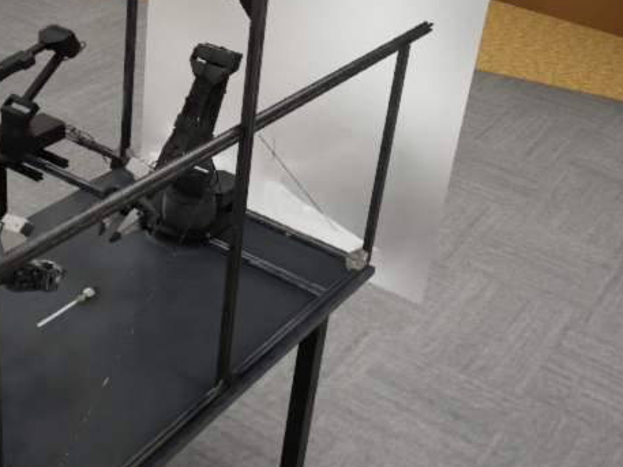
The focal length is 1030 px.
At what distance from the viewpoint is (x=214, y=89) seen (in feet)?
8.146

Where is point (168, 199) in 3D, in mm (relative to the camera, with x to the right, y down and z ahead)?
(-352, -84, 2529)

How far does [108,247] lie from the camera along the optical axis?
2488 mm

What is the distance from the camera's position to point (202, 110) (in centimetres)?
250.1

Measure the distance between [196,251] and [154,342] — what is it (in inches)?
14.68

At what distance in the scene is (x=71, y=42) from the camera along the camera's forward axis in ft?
9.128

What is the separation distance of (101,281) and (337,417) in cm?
109.1

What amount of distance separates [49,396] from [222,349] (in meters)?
0.353

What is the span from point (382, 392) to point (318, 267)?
91.2 cm

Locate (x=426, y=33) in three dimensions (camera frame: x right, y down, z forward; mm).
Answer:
(255, -446, 2306)

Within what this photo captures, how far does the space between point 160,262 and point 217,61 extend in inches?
19.49

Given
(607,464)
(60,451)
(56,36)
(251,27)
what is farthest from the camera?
(607,464)

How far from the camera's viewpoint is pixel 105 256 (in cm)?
245.3

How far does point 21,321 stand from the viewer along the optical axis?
86.81 inches

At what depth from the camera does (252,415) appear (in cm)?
314.1

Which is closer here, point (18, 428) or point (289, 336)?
point (18, 428)

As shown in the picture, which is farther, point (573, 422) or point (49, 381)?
point (573, 422)

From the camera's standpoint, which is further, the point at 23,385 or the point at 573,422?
the point at 573,422

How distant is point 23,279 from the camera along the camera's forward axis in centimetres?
203.5

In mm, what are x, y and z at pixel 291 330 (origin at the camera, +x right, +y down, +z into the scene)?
(-45, 212, 2274)

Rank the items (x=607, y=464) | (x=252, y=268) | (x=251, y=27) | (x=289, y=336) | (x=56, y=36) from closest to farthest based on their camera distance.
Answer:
(x=251, y=27), (x=289, y=336), (x=252, y=268), (x=56, y=36), (x=607, y=464)

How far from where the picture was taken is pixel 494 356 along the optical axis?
11.653ft

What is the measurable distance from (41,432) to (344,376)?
5.069 feet
